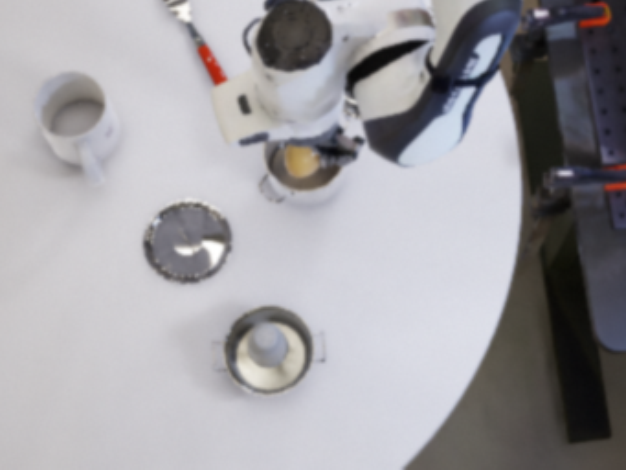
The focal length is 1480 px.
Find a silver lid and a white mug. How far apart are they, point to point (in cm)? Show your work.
Silver lid: pixel (178, 245), depth: about 170.3 cm
White mug: pixel (79, 112), depth: about 173.9 cm
Offset in the image plane: about 19.6 cm
Depth offset = 173.9 - 170.3 = 3.6 cm
Distance = sqrt(offset in the image plane^2 + depth offset^2) = sqrt(19.6^2 + 3.6^2) = 19.9 cm
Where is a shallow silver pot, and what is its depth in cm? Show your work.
Location: (292, 324)
Opposite edges: (236, 381), (302, 319)
Apparent span = sqrt((302 - 236)^2 + (381 - 319)^2) = 91 px
Actual span: about 10.3 cm
Distance = focal length * actual span / apparent span = 1480 * 10.3 / 91 = 167.5 cm
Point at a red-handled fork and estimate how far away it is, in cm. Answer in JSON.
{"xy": [217, 76], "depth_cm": 175.9}
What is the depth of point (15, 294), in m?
1.67
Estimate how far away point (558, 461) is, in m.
2.40
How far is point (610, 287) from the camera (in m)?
1.69
